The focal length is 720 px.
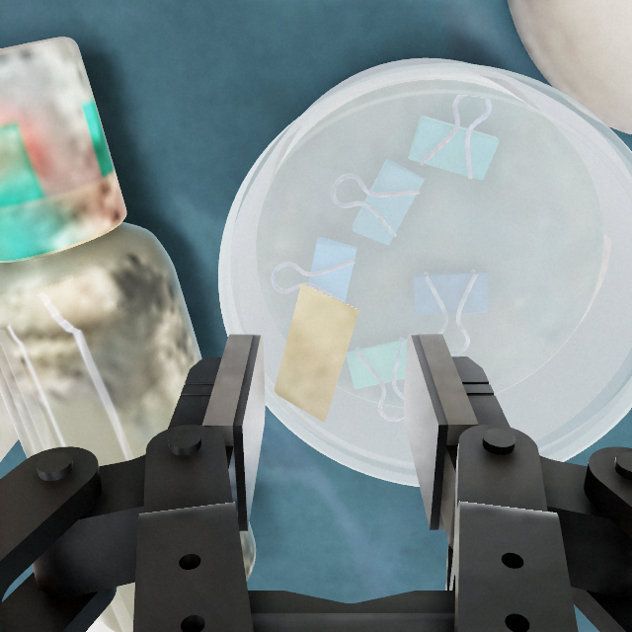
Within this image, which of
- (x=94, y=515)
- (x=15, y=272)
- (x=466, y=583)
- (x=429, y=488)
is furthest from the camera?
(x=15, y=272)

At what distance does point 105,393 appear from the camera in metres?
0.20

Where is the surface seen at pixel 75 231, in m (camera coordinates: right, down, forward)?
(-0.064, -0.023, 0.192)

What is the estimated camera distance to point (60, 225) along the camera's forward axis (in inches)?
7.46

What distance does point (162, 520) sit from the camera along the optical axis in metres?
0.09

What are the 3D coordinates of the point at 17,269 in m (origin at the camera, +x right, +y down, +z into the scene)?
(-0.081, -0.013, 0.194)

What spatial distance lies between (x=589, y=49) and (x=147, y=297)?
13.3 centimetres

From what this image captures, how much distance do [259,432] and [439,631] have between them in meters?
0.07

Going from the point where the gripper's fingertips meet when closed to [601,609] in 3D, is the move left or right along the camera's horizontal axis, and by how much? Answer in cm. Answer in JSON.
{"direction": "right", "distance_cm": 3.8}

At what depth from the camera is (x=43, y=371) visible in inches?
7.64

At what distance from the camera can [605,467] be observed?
0.11 meters

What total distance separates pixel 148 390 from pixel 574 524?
0.13 m

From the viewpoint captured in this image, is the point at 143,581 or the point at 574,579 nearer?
the point at 143,581

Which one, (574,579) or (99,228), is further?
(99,228)

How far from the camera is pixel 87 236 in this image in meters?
0.19

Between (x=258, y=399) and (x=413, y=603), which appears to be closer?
(x=413, y=603)

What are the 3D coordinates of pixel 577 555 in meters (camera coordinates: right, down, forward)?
(0.039, 0.036, 0.107)

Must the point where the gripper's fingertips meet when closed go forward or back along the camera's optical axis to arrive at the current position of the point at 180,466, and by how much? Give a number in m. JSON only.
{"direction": "back", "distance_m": 0.044}

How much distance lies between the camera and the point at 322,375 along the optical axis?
179mm

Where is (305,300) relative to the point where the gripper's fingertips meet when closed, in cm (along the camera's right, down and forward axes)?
(-0.7, -1.9, 2.1)

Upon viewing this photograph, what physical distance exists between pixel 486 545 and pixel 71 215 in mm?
146

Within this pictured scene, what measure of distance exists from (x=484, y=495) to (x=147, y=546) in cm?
4.6

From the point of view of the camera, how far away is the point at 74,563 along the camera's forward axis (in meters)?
0.11

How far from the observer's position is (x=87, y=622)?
0.11 meters

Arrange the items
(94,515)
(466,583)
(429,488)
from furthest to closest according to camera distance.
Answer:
(429,488) > (94,515) > (466,583)

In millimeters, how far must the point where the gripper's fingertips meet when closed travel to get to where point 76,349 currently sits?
80

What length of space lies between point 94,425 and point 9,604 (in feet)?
0.32
